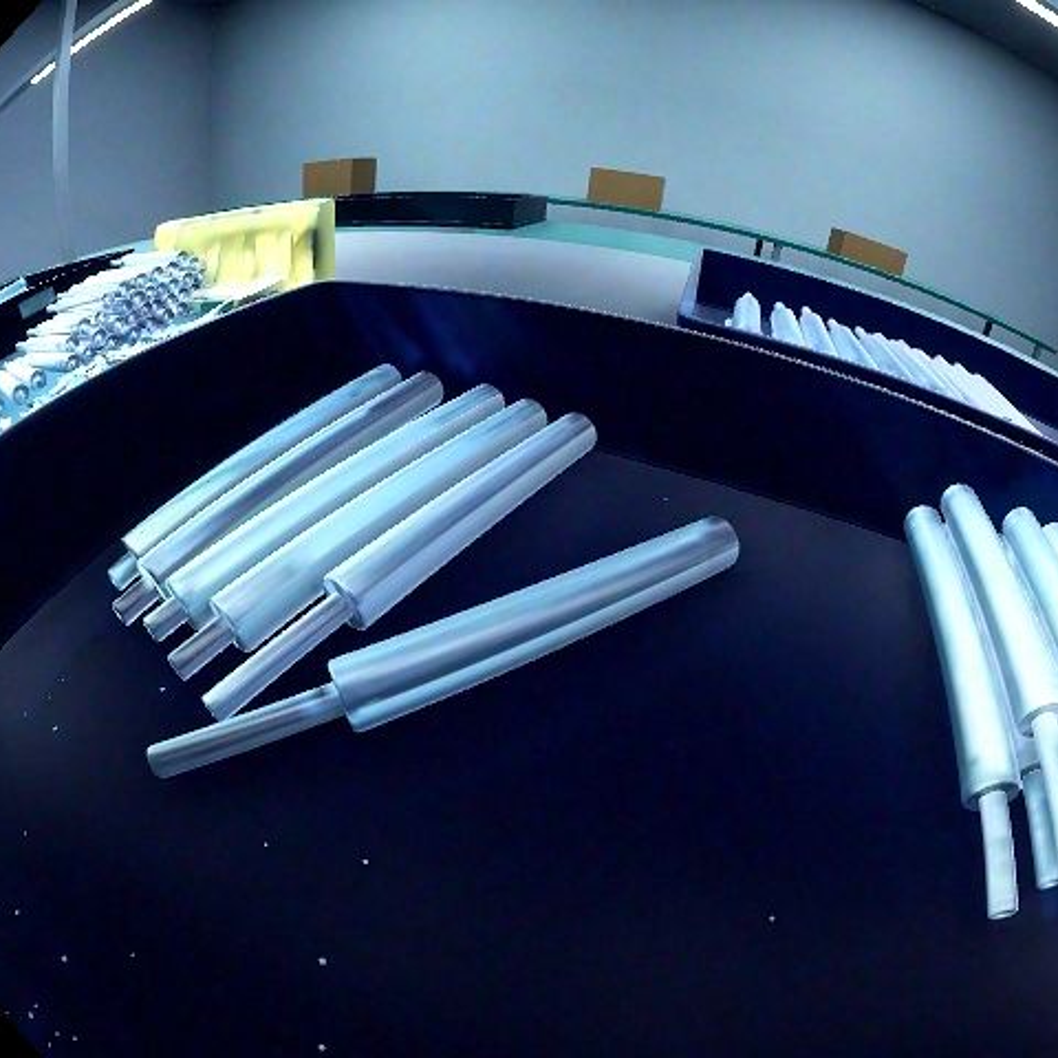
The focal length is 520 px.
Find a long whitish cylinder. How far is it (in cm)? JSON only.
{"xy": [470, 514], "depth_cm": 13.6}
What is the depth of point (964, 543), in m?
0.140
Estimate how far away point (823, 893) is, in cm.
7.6
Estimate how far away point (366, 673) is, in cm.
9.0
